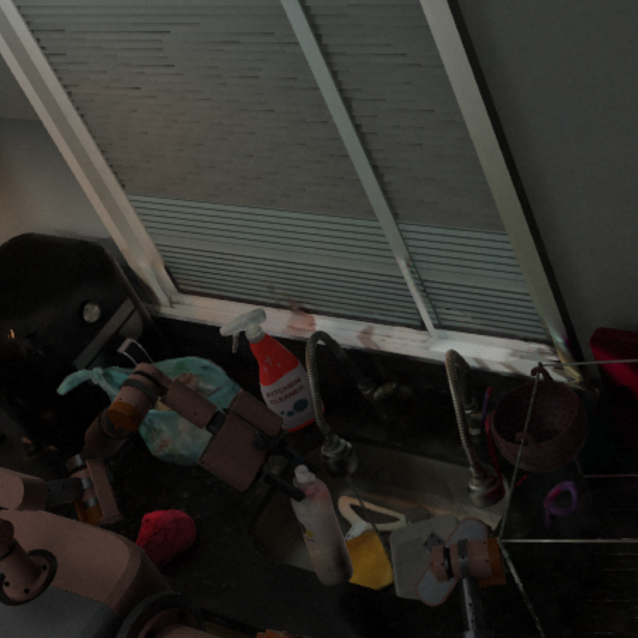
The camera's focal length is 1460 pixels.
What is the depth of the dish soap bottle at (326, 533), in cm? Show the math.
Physical size ~ 5.9 cm
Opposite edges: (305, 540), (340, 529)
Size in pixels = sqrt((340 - 305)**2 + (540 - 529)**2) = 37 px
Distance from the camera = focal length * physical size / size in pixels = 1460 * 5.9 / 37 = 232.8 cm
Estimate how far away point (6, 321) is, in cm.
275.8
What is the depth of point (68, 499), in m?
2.426
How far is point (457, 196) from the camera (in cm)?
228.7
